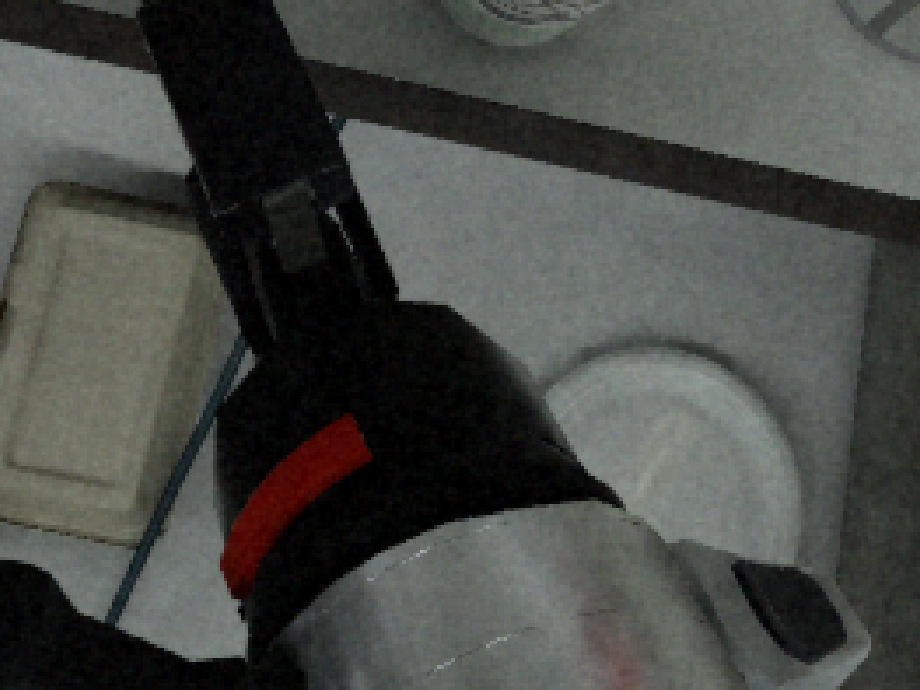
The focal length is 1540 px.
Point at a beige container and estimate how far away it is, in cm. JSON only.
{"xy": [71, 429], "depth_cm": 101.5}
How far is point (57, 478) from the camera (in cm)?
100.4
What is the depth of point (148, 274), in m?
1.047
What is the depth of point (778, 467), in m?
1.161
